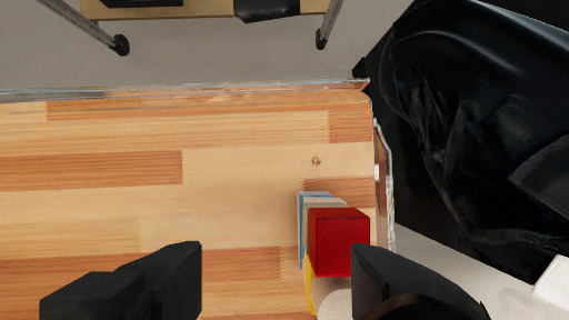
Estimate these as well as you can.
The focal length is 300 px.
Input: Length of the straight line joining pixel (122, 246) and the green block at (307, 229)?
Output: 0.183 m
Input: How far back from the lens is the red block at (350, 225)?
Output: 0.151 m
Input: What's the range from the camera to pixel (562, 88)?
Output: 0.289 m
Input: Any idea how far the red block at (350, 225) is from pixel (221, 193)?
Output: 0.146 m
